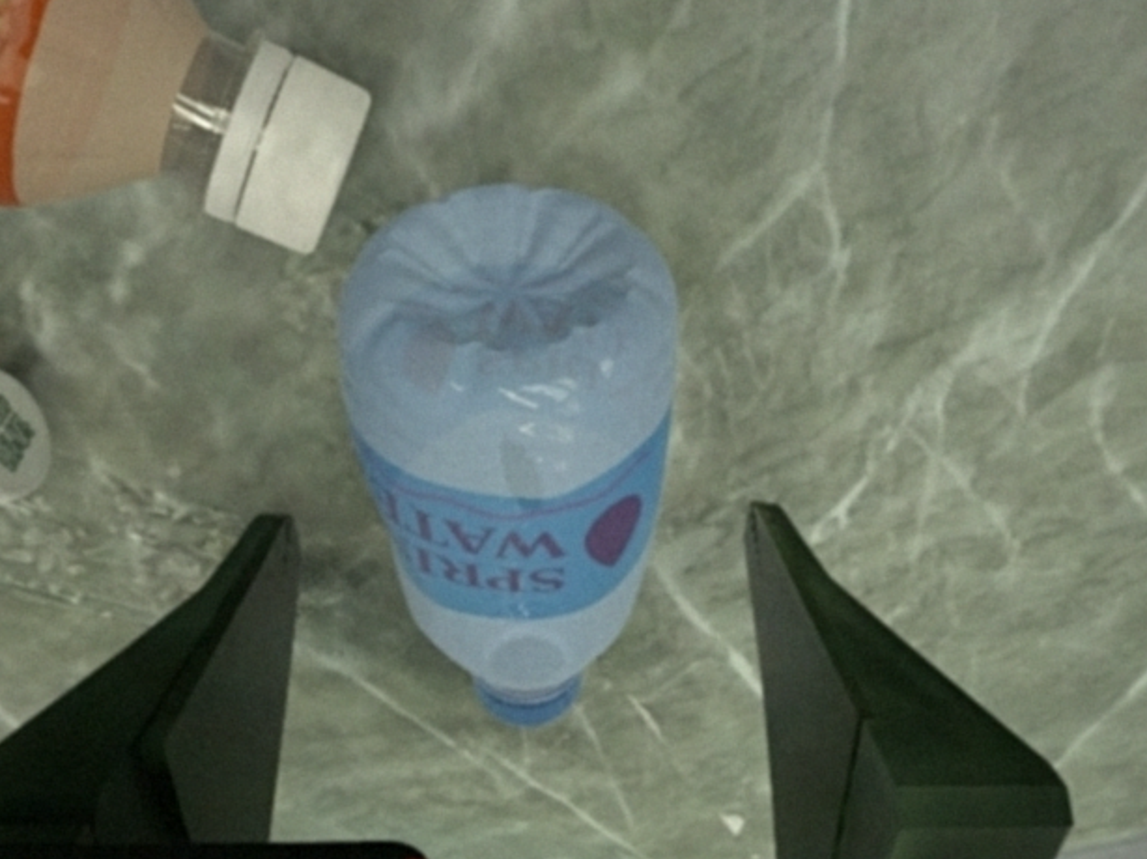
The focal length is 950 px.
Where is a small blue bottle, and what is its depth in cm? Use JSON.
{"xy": [494, 471], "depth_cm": 16.2}
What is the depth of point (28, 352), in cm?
23.1
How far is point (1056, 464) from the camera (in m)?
0.26
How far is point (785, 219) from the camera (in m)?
0.21
